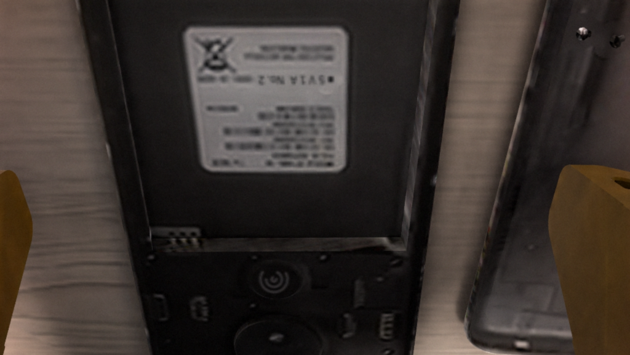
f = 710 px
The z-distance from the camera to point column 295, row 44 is 0.140 m.
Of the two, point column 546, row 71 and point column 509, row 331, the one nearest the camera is point column 546, row 71.
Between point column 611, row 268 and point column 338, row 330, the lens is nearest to point column 611, row 268.
